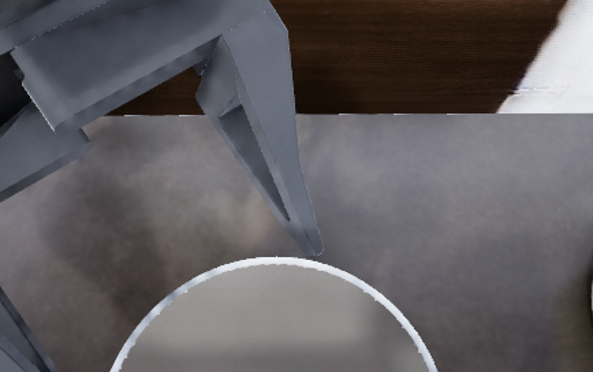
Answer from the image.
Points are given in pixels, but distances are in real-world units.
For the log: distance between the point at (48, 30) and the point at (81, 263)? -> ~13.6 centimetres
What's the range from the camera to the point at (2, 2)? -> ~9.3 centimetres
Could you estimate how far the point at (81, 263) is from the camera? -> ~25.2 centimetres
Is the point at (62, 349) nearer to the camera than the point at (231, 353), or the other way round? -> The point at (231, 353)
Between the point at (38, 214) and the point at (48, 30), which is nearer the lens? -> The point at (48, 30)
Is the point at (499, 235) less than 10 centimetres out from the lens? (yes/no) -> No
